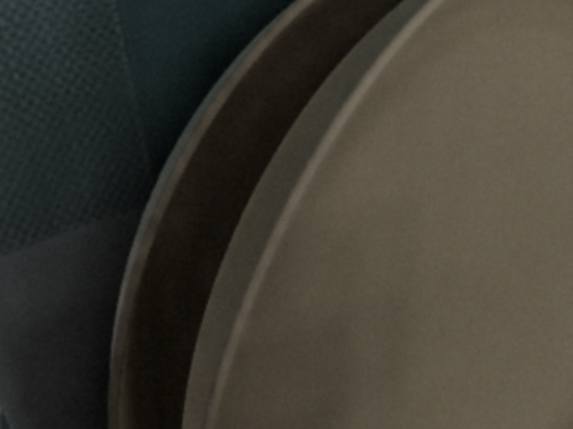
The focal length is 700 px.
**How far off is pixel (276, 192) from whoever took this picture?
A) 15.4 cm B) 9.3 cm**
B

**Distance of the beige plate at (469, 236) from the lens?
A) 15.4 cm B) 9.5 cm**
A

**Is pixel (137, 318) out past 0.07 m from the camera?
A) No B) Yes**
B

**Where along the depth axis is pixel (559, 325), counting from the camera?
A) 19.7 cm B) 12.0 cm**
A

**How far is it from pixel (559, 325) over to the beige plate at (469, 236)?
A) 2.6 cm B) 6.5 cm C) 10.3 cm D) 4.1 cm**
B

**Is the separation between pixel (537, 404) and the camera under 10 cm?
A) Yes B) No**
B

